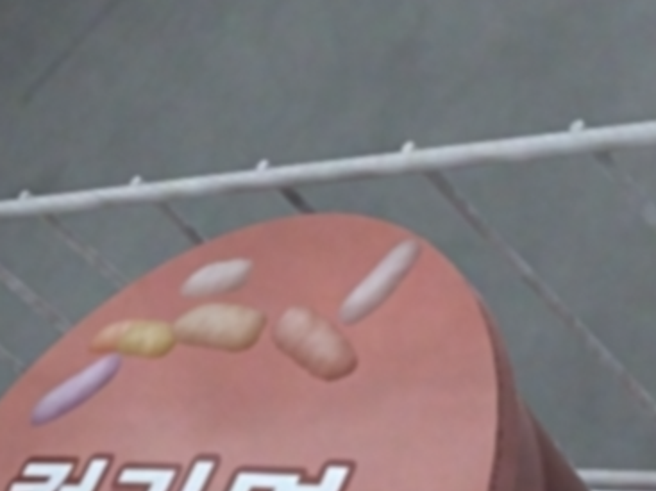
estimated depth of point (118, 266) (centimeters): 112.0
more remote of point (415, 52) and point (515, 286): point (415, 52)
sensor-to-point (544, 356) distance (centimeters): 86.0
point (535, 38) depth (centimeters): 100.4
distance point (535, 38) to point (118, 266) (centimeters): 27.3
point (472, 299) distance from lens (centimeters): 22.0
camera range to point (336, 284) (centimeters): 23.7
